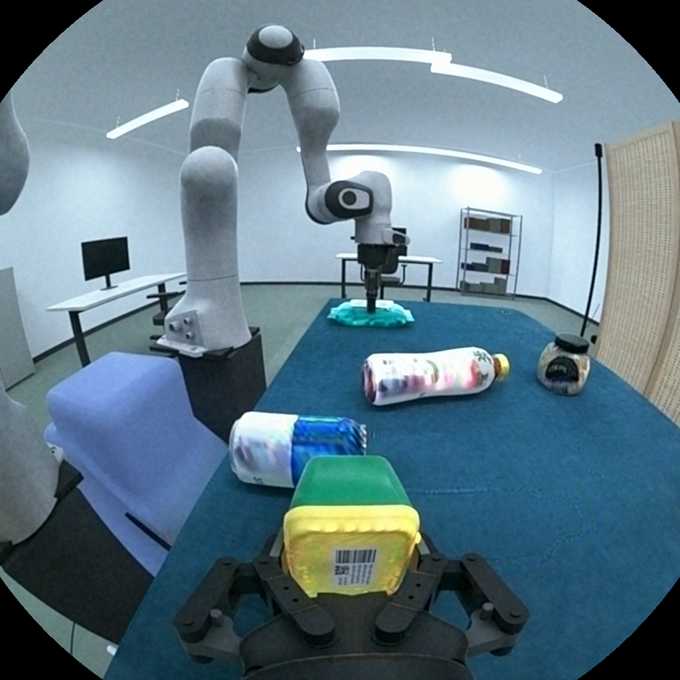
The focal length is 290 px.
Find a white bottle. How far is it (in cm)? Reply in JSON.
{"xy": [396, 371], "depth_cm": 34.2}
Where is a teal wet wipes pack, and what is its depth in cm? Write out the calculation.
Position in the image: (380, 318)
Edges: (330, 311), (411, 314)
Size in the image = √((411 - 330)² + (314 - 311)²) = 81 px
True size ≈ 20.6 cm
Depth = focal length · true size / size in the image = 290 · 20.6 / 81 = 73.8 cm
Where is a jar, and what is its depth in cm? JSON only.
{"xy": [554, 374], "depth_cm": 37.1}
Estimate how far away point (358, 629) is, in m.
0.067
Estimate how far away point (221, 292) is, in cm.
50.8
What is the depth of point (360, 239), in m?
0.624
